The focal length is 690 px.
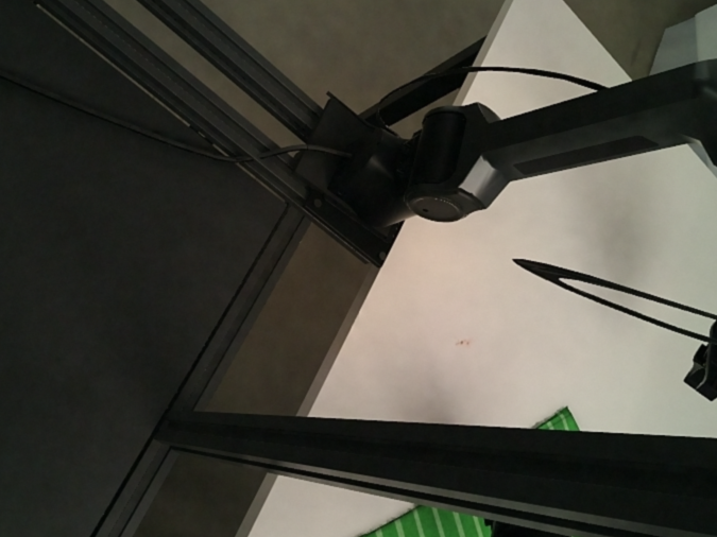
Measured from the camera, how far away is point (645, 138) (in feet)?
1.661

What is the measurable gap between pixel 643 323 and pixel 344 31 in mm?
1108

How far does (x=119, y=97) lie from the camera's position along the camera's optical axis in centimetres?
64.6

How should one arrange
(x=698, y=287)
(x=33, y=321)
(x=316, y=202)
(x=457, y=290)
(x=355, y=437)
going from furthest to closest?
1. (x=698, y=287)
2. (x=457, y=290)
3. (x=316, y=202)
4. (x=33, y=321)
5. (x=355, y=437)

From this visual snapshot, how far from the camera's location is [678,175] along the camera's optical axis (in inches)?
44.62

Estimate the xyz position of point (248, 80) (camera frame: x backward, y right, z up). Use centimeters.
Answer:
(-70.8, -11.4, 19.5)

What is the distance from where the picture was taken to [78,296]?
0.597 m

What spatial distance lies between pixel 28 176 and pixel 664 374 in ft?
2.929

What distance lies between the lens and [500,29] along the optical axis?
3.109 feet

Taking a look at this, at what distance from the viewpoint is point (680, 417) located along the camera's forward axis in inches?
40.72

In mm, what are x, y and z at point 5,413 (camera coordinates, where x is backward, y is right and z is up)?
(-552, -287, -118)

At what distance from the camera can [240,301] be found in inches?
27.12

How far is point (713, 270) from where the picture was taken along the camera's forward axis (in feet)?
3.763

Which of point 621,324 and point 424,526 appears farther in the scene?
point 621,324

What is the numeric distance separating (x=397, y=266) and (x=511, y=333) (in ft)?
0.620

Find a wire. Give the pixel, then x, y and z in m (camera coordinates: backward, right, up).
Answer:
[152,136], at (-0.645, -0.195, 0.125)

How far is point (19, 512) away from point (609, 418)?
733mm

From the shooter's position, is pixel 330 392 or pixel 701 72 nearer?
pixel 701 72
